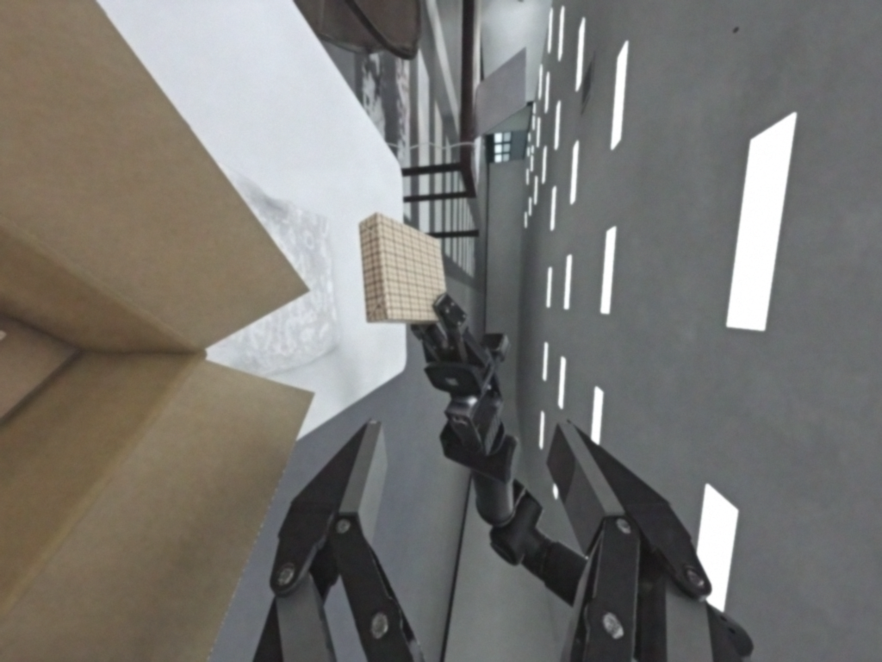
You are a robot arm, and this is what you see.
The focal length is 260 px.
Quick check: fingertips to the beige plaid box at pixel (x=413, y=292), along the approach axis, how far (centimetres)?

roughly 17.1 centimeters

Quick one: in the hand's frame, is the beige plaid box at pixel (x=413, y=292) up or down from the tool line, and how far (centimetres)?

up: 1.3 centimeters

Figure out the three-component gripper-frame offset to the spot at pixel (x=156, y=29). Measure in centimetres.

left: 24.3 centimeters, up: 22.3 centimeters, forward: 20.5 centimeters

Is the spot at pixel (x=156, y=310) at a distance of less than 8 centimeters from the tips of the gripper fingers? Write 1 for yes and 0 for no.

0

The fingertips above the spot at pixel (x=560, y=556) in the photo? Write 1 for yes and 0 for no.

1

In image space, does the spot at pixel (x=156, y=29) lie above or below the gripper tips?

above

